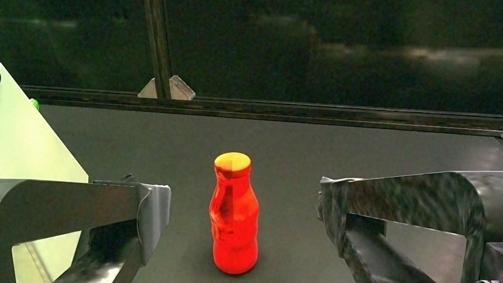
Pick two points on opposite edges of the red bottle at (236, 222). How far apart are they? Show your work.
True span: about 2.7 cm
Edge pixels: (211, 222), (257, 222)
Apparent span = 257 - 211 = 46 px
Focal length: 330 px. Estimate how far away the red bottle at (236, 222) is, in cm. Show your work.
Depth = focal length * true span / apparent span = 330 * 2.7 / 46 = 19.4 cm
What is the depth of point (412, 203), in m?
0.065
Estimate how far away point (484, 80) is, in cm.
38.2
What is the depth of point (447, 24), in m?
0.363
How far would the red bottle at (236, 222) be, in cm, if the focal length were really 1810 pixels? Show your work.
Depth = focal length * true span / apparent span = 1810 * 2.7 / 46 = 106.2 cm
